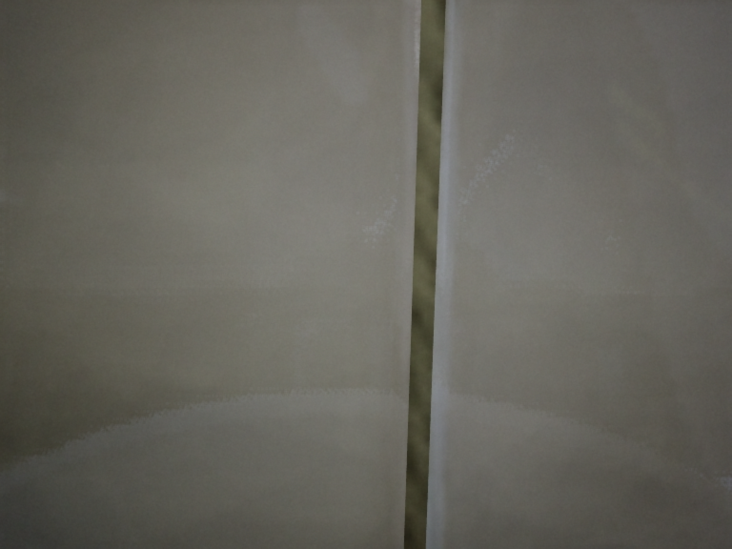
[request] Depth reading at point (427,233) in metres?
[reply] 0.078
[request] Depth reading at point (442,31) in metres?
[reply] 0.075
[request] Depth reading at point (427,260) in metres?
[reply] 0.078
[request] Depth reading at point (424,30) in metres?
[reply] 0.075
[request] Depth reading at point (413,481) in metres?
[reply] 0.082
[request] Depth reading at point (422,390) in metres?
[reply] 0.081
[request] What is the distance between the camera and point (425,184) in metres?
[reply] 0.077
